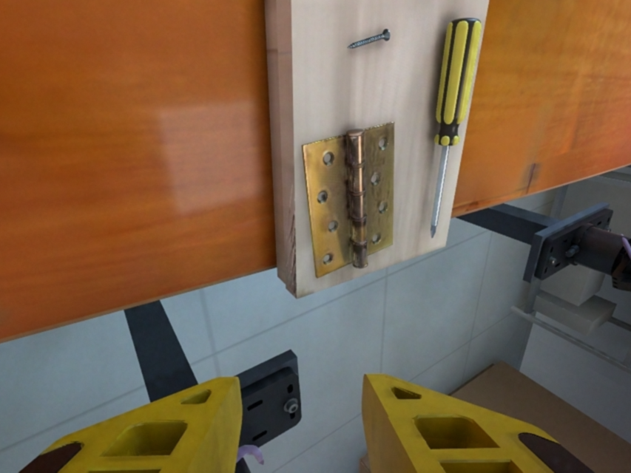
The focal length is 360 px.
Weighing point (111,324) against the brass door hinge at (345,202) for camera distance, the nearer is the brass door hinge at (345,202).
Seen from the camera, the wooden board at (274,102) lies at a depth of 238 millimetres.
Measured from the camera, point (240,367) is 1315 millimetres away.
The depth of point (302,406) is 1611 millimetres.
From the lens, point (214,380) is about 84 millimetres away.
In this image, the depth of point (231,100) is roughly 230 millimetres.
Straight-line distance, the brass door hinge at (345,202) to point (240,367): 1201 millimetres.
